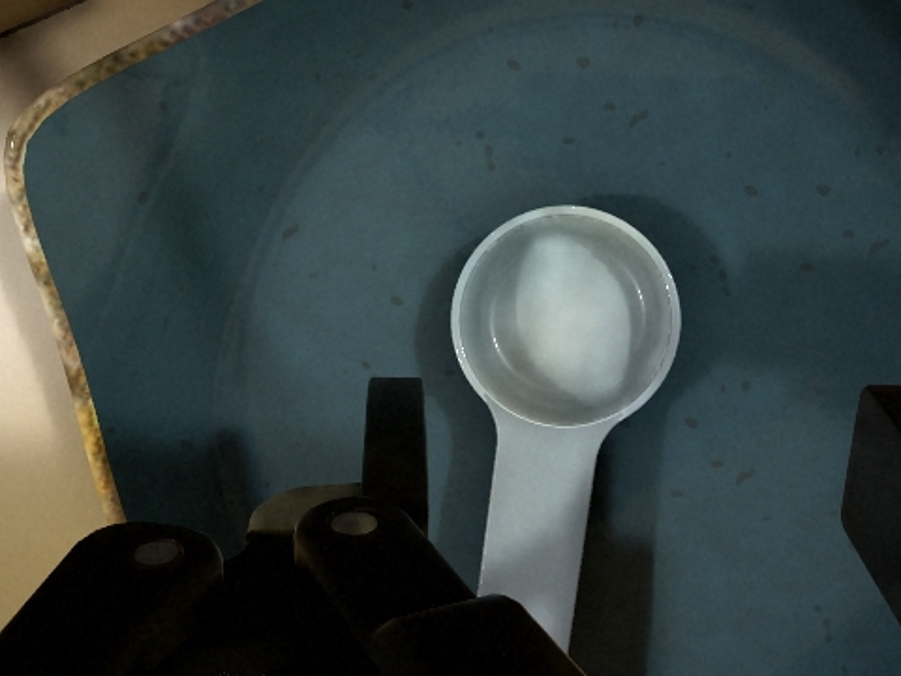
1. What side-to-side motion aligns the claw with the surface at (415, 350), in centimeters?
3.1 centimeters to the left.
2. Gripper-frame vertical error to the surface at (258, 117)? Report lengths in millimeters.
28 millimeters up.
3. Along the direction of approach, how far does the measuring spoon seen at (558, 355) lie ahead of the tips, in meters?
0.070 meters.
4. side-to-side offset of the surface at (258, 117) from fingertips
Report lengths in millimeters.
60 millimeters to the left.
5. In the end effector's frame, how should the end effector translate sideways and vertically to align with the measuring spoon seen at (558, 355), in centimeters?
0.3 centimeters to the left, 1.7 centimeters down.
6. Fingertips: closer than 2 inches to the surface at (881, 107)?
No.
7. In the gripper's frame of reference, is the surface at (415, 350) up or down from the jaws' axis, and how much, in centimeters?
1.9 centimeters down.
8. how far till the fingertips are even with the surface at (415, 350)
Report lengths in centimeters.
7.9 centimeters.
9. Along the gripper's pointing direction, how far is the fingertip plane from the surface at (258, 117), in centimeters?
8.0 centimeters.
